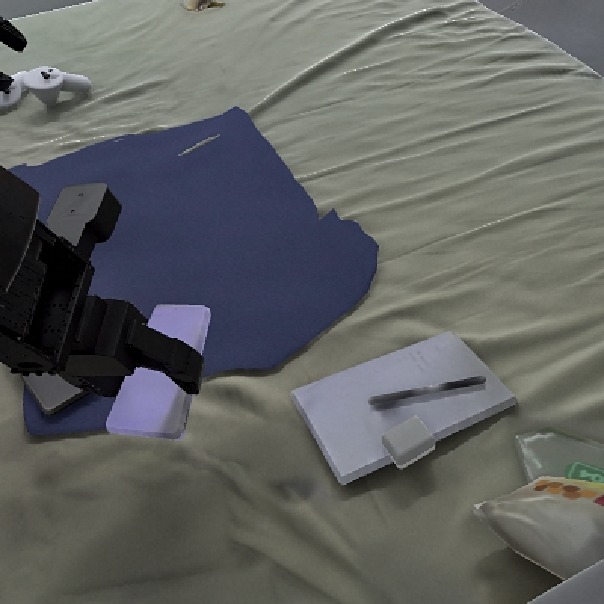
Please work out how wide the white charger is. (in cm) Reply in plain English.
=> A gripper closing on the white charger needs an opening of about 5.0 cm.
Looking at this photo, what's the depth of the white flat box? (in cm) Reply in plain English.
=> The camera sees the white flat box at a depth of 82.8 cm.
Compare the depth of the white charger and the white hand controller at (x=47, y=77); which is closer to the camera? Reply in plain English.
=> Of the white hand controller at (x=47, y=77) and the white charger, the one nearer the lens is the white charger.
